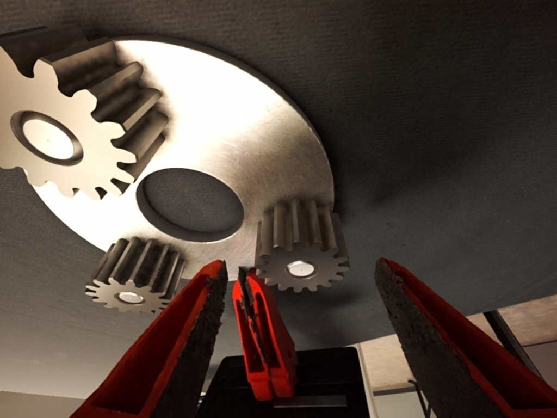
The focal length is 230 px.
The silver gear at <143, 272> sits 12.1 centimetres from the camera.
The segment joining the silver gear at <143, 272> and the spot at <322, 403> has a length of 12.7 centimetres.
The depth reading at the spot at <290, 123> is 8.3 centimetres.
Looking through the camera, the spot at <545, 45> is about 7.4 centimetres away.
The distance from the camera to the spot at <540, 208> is 12.4 centimetres.
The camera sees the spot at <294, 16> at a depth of 6.9 centimetres.
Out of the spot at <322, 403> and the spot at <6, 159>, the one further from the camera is the spot at <322, 403>.
